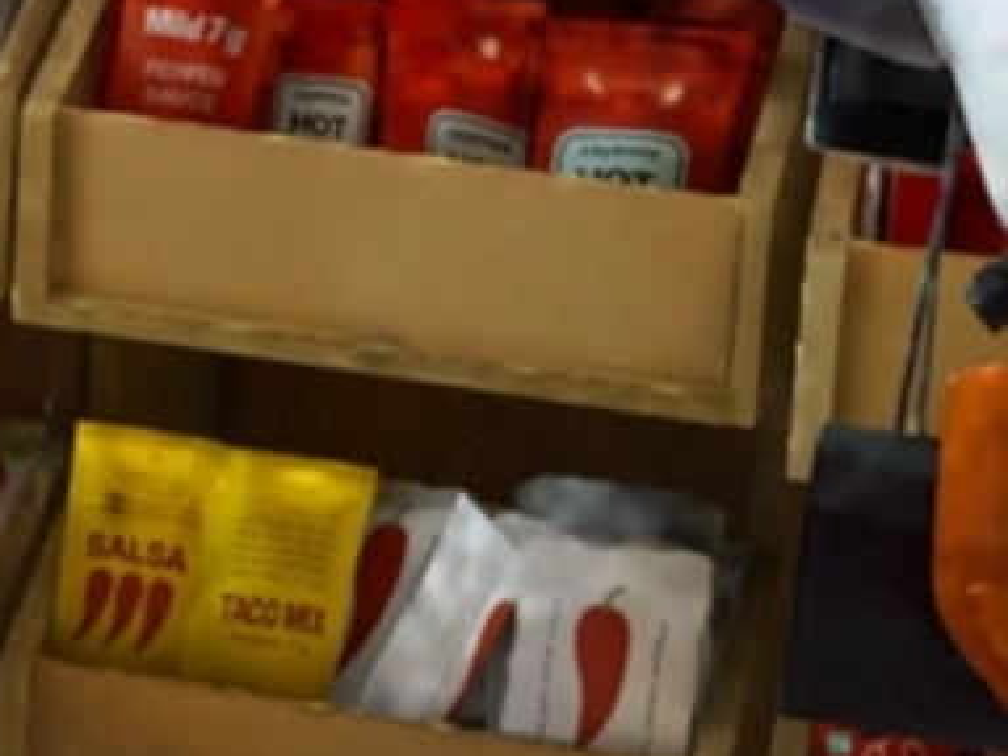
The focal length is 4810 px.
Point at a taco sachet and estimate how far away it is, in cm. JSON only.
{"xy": [300, 549], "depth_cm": 107.5}
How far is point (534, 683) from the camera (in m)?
1.05
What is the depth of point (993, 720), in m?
0.71
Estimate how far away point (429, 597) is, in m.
1.06
